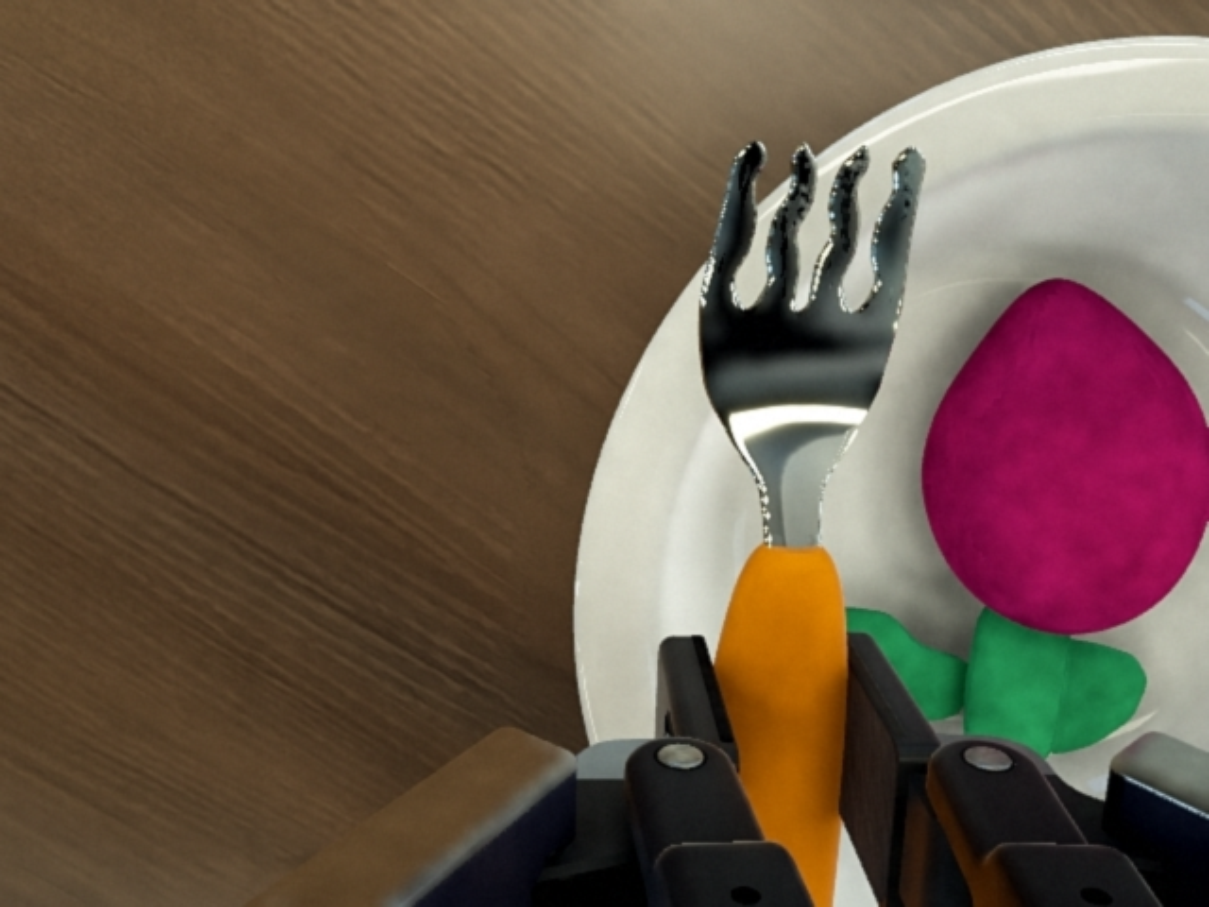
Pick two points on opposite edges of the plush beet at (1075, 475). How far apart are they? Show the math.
Actual size ≈ 9.3 cm
Edge pixels: (963, 717), (1143, 331)
Size in pixels = √((1143 - 963)² + (717 - 331)²) = 426 px
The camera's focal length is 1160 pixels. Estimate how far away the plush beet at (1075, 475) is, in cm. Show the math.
Distance = focal length · actual size / size in pixels = 1160 · 9.3 / 426 = 25.3 cm
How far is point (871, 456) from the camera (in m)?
0.28
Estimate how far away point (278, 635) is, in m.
0.28
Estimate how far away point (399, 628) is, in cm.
28.3
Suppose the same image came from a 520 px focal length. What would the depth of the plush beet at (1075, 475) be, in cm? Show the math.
Distance = focal length · actual size / size in pixels = 520 · 9.3 / 426 = 11.4 cm
